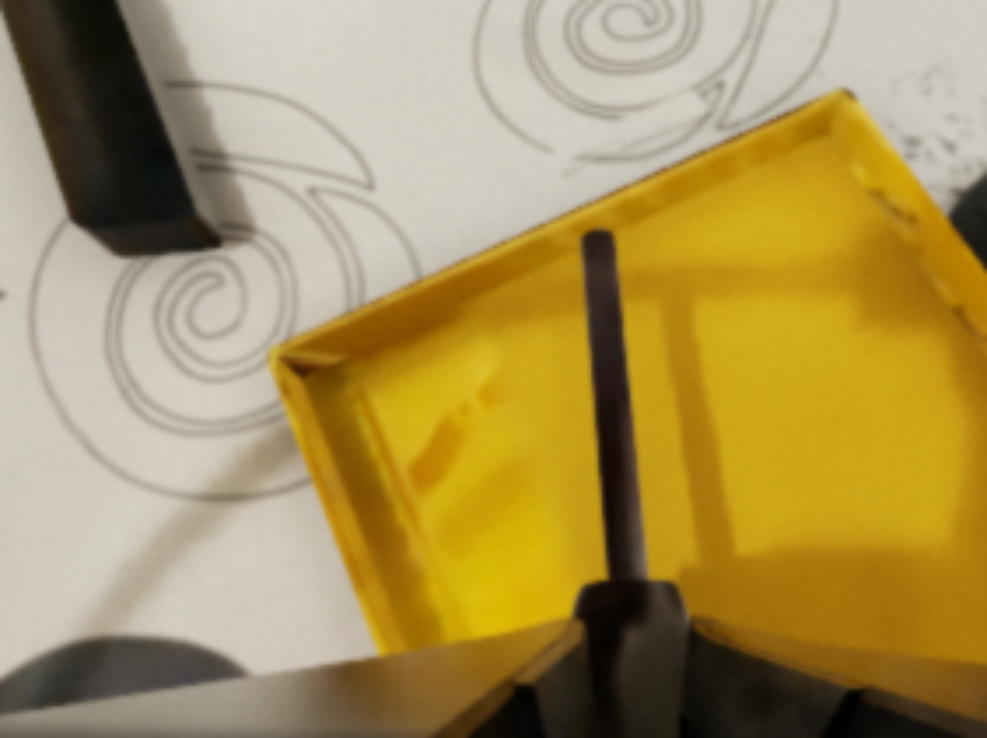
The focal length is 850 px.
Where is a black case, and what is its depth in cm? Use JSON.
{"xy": [99, 148], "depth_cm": 14.2}
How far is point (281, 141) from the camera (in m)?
0.155
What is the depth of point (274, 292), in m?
0.145
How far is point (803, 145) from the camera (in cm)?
15.1
